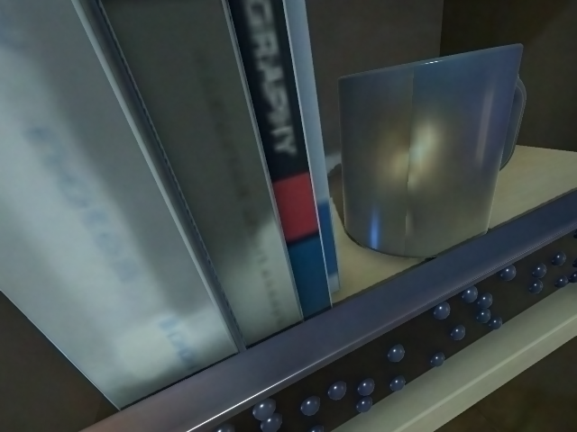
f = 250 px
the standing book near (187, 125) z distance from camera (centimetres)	5.6
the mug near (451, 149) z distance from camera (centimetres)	11.2
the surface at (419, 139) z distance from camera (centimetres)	11.3
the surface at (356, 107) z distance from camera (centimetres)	12.5
